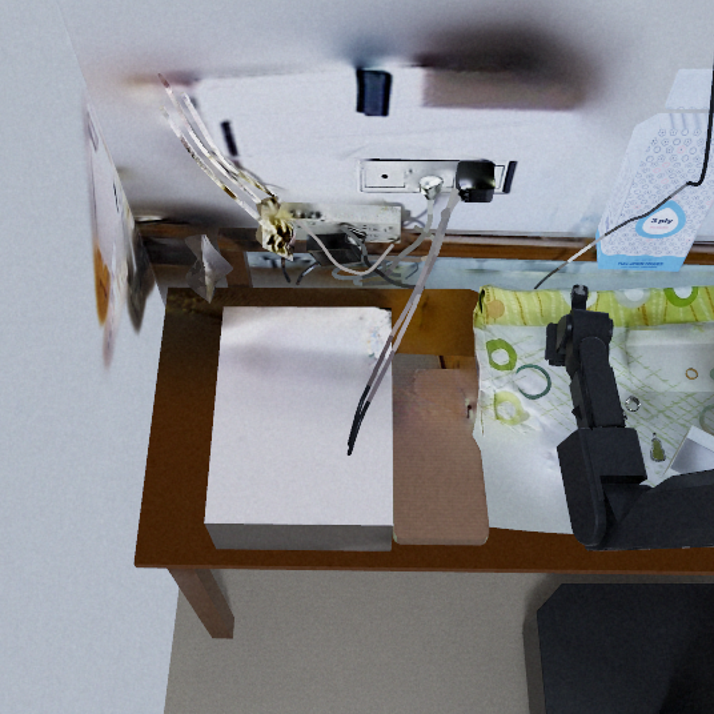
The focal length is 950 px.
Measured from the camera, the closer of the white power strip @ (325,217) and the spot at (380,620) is the white power strip @ (325,217).
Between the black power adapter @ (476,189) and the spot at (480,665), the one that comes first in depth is the black power adapter @ (476,189).
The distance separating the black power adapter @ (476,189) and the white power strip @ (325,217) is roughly 0.28 m.
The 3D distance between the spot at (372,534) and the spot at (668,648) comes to 0.86 m.
